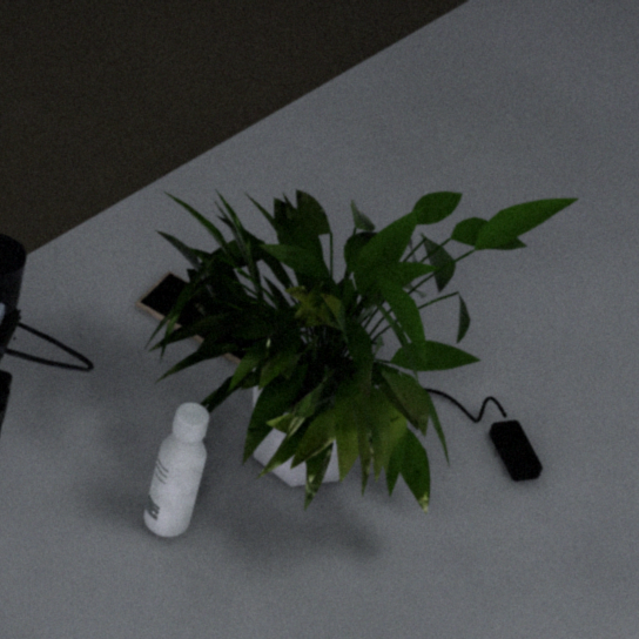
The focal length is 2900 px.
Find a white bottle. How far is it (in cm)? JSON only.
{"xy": [170, 472], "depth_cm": 299.3}
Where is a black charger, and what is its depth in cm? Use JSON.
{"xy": [508, 438], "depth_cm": 323.4}
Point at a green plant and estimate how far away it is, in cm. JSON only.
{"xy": [350, 415], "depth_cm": 295.7}
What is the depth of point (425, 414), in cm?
289.1
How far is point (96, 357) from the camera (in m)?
3.23
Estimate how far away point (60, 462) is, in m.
3.11
